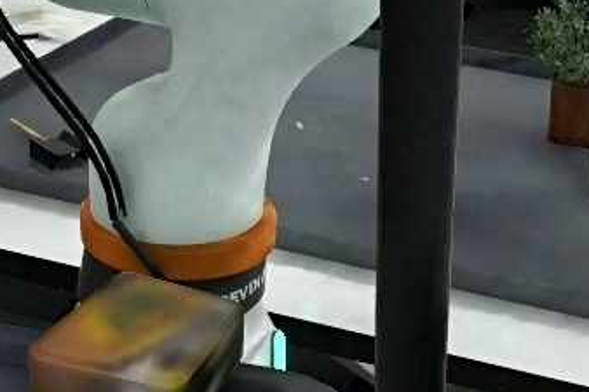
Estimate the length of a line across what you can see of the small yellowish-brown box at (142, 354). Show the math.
Physical span ≈ 9.0 cm
Endpoints: (49, 331), (229, 376)
Span in the image = √((229 - 49)² + (376 - 331)²) = 186 px
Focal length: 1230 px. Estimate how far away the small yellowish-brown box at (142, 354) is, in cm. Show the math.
Distance = focal length × physical span / span in the image = 1230 × 9.0 / 186 = 59.5 cm
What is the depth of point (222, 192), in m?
0.736
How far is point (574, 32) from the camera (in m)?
1.332
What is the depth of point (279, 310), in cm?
103.7
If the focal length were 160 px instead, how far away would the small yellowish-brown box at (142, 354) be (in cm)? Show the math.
Distance = focal length × physical span / span in the image = 160 × 9.0 / 186 = 7.7 cm
